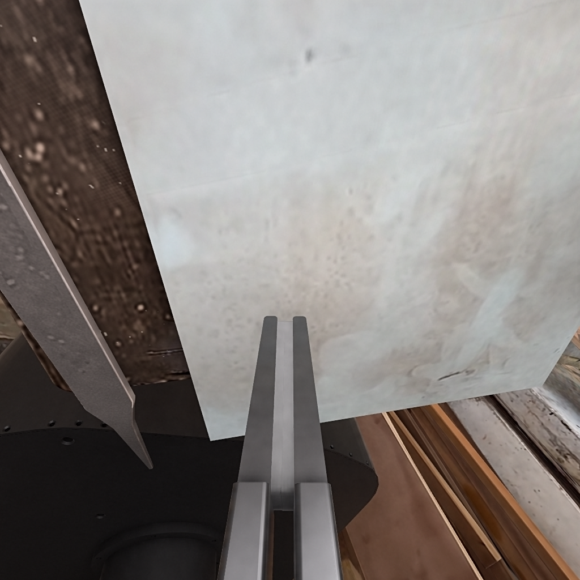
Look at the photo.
Input: How far in front of the tool tip does pixel (27, 220) sit along the tool axis, ignoring sideways offset? Roughly is fine. Don't use digits.
Output: four centimetres
Input: How far to go forward till I'm level with the grey steel flat file located at (75, 341)? Roughly is fine. Don't use digits.
Output: three centimetres
Input: Side of the grey steel flat file located at (75, 341) with respect to the end effector: left or right?
Output: left
Input: Along the approach axis, how far is pixel (494, 18) ahead of the jaws? Roughly is fine. Don't use digits.
Output: seven centimetres
Input: lateral delta fingertips to pixel (494, 18)
Roughly is fine. Don't use digits.
Output: right by seven centimetres
Input: For alignment with pixel (27, 220), is a left correction of the hand required?
Output: yep
